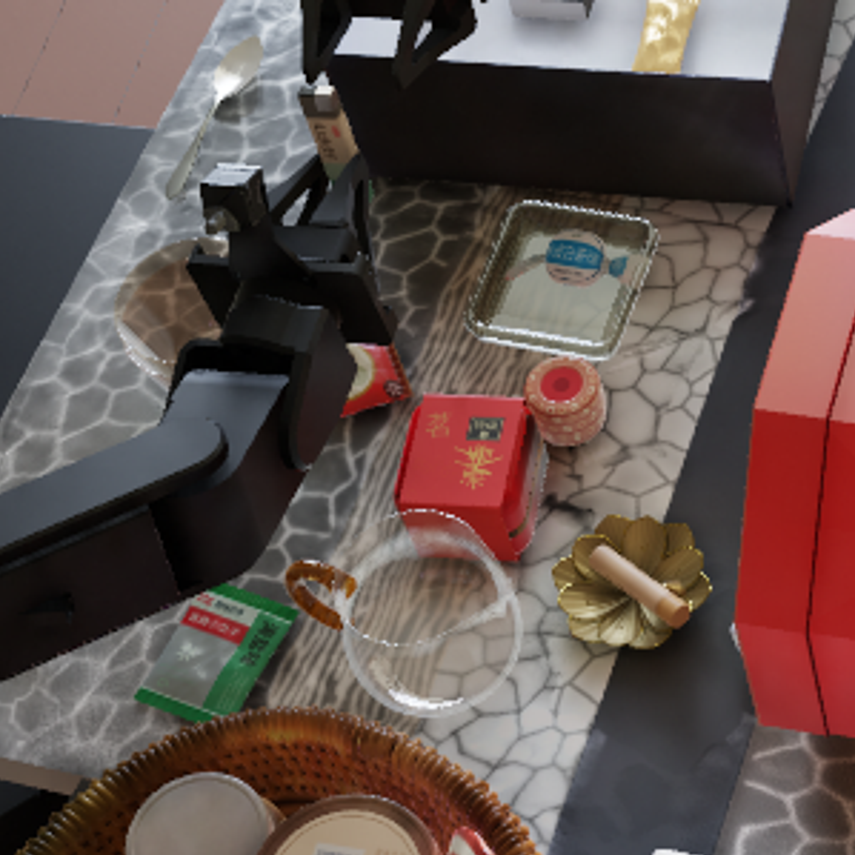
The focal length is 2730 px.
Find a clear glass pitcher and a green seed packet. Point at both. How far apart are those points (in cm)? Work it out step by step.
Clear glass pitcher: at (464, 639), depth ≈ 146.8 cm
Green seed packet: at (213, 659), depth ≈ 156.0 cm
Difference in the image plane ≈ 15.3 cm
Depth difference = 156.0 - 146.8 = 9.2 cm
Total distance = √(difference in the image plane² + depth difference²) = √(15.3² + 9.2²) = 17.9 cm
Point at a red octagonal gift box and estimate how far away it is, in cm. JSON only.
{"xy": [804, 650], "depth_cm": 133.2}
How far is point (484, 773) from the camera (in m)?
1.503
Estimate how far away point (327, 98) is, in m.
1.467
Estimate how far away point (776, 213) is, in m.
1.693
